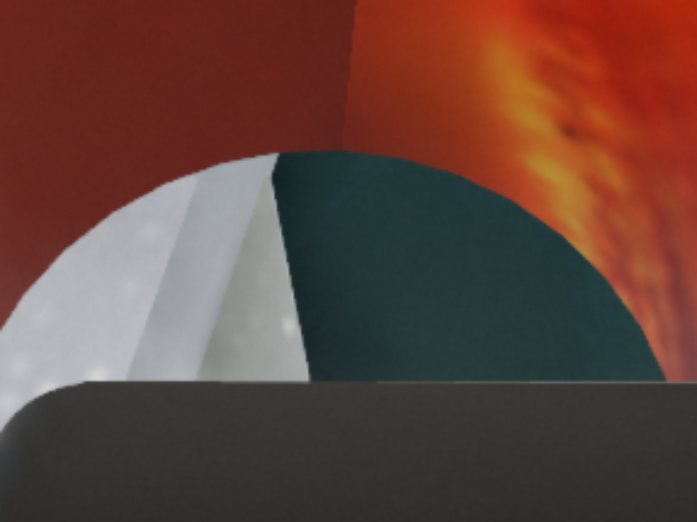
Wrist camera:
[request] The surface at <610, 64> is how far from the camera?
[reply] 133 millimetres
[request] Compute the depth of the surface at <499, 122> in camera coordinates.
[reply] 149 millimetres
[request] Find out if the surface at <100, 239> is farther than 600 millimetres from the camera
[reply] nope
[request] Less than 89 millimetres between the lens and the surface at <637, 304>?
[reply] nope
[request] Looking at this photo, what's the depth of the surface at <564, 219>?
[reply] 156 millimetres
